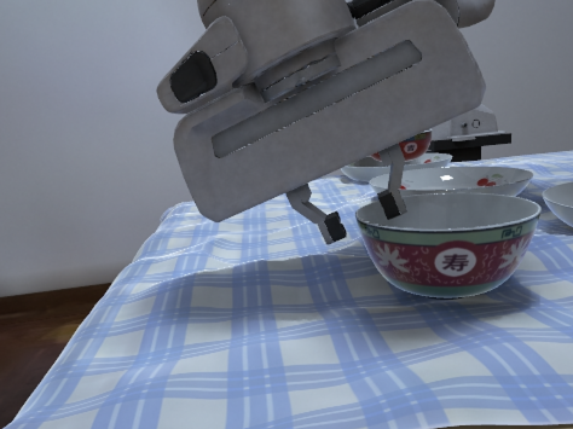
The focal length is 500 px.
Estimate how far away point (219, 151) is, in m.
0.335
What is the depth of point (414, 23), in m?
0.295
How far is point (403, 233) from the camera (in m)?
0.293
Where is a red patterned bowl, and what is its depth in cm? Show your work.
Pixel: (486, 233)
Edges: (366, 246), (527, 246)
Apparent size = 527 − 366 = 161 px
Physical size ≈ 9.5 cm
Distance = focal length × physical size ÷ apparent size = 500 × 9.5 ÷ 161 = 29.5 cm
